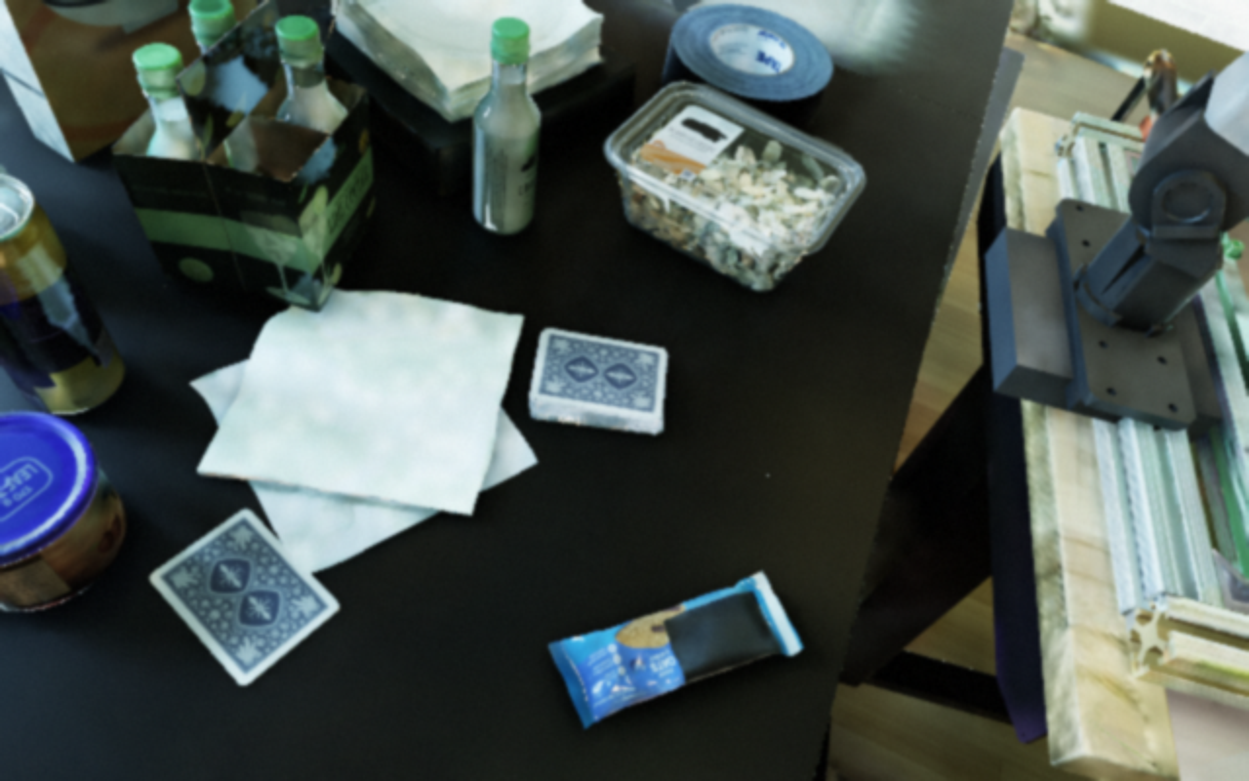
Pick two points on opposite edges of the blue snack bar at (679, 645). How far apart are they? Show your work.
Actual span ≈ 13.7 cm
Opposite edges: (567, 685), (784, 609)
Span in pixels = sqrt((784 - 567)^2 + (685 - 609)^2) = 230 px
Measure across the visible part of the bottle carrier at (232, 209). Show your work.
Actual span ≈ 18.8 cm
Opposite edges: (165, 278), (355, 84)
Span in pixels = sqrt((355 - 165)^2 + (278 - 84)^2) = 272 px
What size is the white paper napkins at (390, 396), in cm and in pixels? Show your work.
Actual span ≈ 16.7 cm
Opposite edges: (244, 375), (497, 413)
Span in pixels = sqrt((497 - 244)^2 + (413 - 375)^2) = 256 px
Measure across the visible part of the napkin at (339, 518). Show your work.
Actual span ≈ 4.4 cm
Opposite edges: (332, 564), (343, 494)
Span in pixels = sqrt((343 - 332)^2 + (564 - 494)^2) = 71 px
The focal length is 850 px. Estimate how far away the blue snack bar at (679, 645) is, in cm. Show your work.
Distance = focal length * actual span / span in pixels = 850 * 13.7 / 230 = 50.6 cm
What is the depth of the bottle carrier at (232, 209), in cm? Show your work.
Distance = focal length * actual span / span in pixels = 850 * 18.8 / 272 = 58.8 cm
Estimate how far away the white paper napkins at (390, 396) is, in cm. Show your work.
Distance = focal length * actual span / span in pixels = 850 * 16.7 / 256 = 55.4 cm
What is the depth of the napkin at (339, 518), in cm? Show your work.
Distance = focal length * actual span / span in pixels = 850 * 4.4 / 71 = 52.7 cm
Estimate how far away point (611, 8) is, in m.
0.890
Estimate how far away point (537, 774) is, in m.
0.445
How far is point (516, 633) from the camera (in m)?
0.487
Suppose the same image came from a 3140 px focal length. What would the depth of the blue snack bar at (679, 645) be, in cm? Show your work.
Distance = focal length * actual span / span in pixels = 3140 * 13.7 / 230 = 187.0 cm
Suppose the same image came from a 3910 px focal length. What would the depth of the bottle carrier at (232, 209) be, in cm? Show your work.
Distance = focal length * actual span / span in pixels = 3910 * 18.8 / 272 = 270.2 cm
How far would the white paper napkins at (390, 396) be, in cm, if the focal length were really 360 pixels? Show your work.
Distance = focal length * actual span / span in pixels = 360 * 16.7 / 256 = 23.5 cm
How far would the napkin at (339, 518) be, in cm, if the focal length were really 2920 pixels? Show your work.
Distance = focal length * actual span / span in pixels = 2920 * 4.4 / 71 = 181.0 cm
